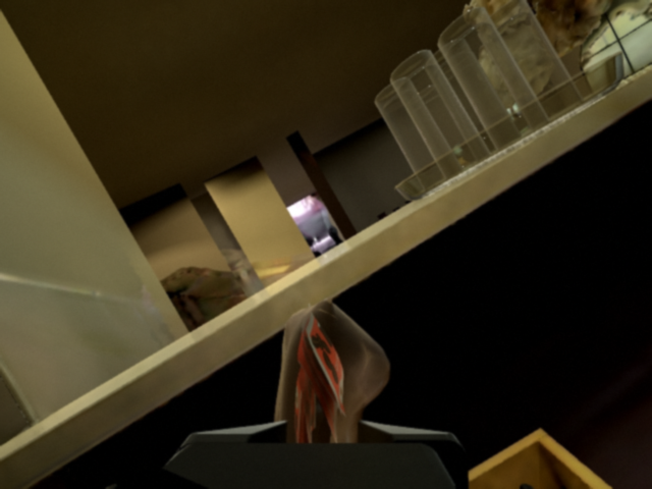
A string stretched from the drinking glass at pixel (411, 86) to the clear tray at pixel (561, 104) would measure 17.1 cm.
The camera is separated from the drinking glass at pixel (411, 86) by 44.8 cm.
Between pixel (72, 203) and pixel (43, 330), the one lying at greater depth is pixel (72, 203).
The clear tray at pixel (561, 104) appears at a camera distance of 37.1 cm.
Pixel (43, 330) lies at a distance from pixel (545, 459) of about 74.5 cm.
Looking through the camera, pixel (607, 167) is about 69.4 cm away.
